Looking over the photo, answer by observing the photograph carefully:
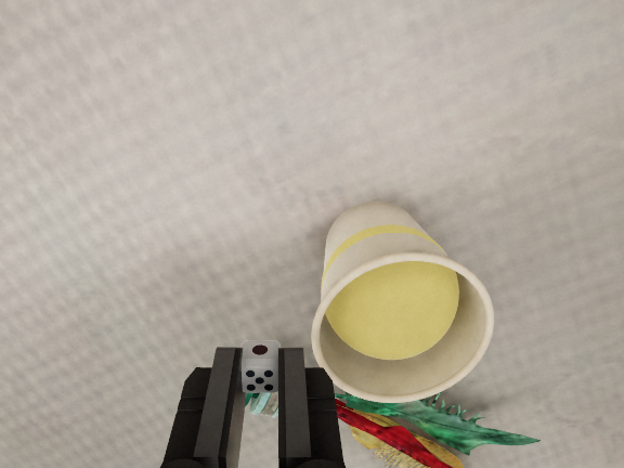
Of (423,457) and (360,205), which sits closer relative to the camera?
(360,205)

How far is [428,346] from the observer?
0.720ft

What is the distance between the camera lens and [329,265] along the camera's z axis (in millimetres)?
227

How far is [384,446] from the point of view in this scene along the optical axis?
13.02 inches

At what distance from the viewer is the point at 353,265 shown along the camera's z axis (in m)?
0.203

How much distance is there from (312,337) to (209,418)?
0.095m

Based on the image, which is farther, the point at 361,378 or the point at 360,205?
the point at 360,205

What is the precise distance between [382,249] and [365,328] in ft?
0.110

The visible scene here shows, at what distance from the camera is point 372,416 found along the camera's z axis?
31.1 centimetres

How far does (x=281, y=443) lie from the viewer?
107 mm

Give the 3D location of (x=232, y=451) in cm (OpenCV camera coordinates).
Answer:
(-1.8, 4.9, 11.5)

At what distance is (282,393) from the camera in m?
0.120

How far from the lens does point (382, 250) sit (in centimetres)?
20.4

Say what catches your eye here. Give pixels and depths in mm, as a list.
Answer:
- feather shuttlecock [462,429]: 300 mm

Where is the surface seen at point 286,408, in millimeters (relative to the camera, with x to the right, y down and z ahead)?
(-6, 39, 116)

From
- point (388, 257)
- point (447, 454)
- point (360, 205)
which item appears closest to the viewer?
point (388, 257)

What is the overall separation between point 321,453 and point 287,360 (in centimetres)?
2.6

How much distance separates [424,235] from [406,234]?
0.035 feet
